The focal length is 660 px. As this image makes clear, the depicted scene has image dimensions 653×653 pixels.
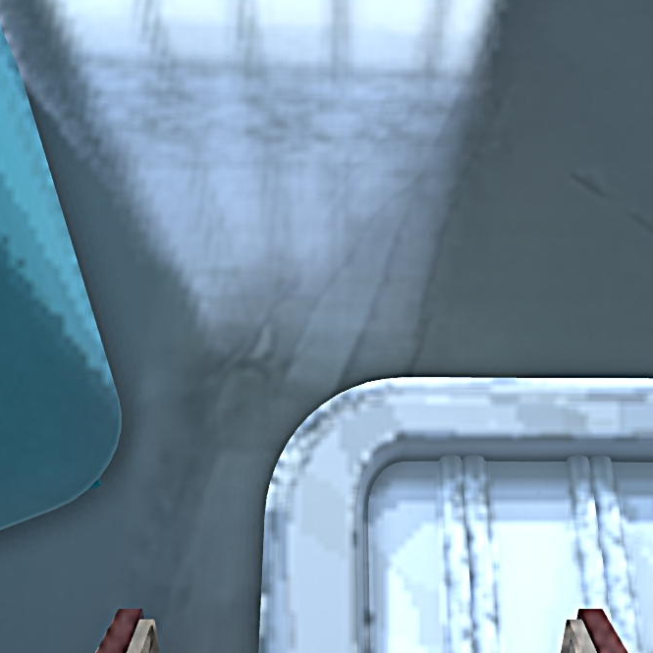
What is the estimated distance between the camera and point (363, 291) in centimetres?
19.9

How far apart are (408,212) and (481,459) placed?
8.4cm

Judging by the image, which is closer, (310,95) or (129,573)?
(129,573)

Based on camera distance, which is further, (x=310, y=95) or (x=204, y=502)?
(x=310, y=95)

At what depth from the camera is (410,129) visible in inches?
8.89

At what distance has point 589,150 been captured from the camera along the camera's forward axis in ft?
0.726

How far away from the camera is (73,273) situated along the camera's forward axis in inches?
6.84

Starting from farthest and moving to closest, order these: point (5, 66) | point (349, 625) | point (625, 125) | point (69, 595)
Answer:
point (625, 125) > point (5, 66) > point (69, 595) > point (349, 625)

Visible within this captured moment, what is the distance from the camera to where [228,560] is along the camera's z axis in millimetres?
166

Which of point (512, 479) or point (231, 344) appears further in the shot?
point (231, 344)

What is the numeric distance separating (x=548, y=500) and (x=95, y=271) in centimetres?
14.5

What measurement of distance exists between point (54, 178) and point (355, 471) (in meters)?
0.140

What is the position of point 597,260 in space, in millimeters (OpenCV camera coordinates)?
(84, -20, 203)

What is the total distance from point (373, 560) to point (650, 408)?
0.259 ft

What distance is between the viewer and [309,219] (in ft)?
0.691

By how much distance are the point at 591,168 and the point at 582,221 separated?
2.1cm

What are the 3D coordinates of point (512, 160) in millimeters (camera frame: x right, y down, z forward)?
(61, -54, 220)

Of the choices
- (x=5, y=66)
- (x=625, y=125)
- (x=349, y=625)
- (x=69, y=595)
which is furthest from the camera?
(x=625, y=125)

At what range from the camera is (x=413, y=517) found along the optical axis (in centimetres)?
16.1

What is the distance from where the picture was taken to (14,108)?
0.570 ft

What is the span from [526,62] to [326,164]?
8.3 cm

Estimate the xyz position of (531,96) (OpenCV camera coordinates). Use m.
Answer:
(0.071, -0.078, 0.232)

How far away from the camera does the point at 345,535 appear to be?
0.149 meters
